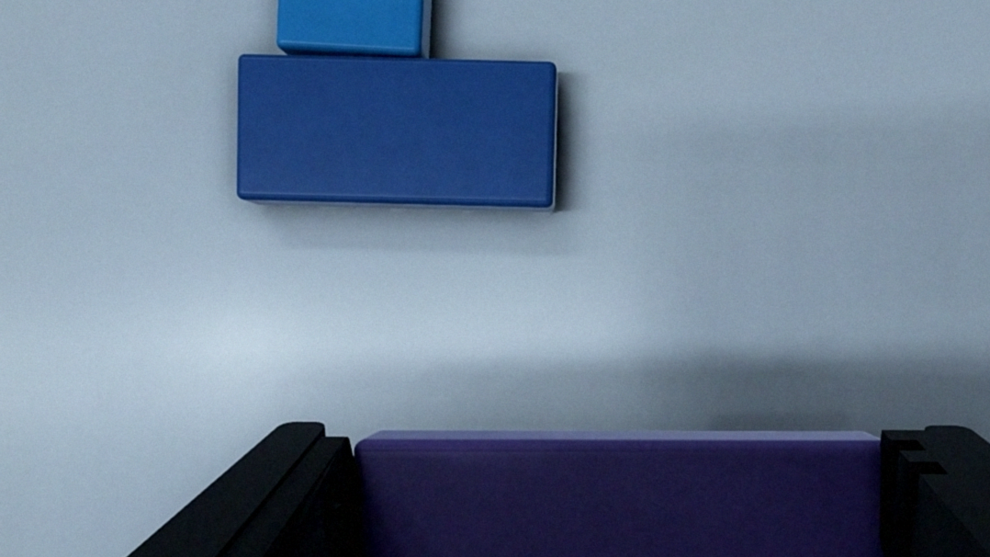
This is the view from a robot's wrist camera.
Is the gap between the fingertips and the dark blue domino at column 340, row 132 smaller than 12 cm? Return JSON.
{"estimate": true}

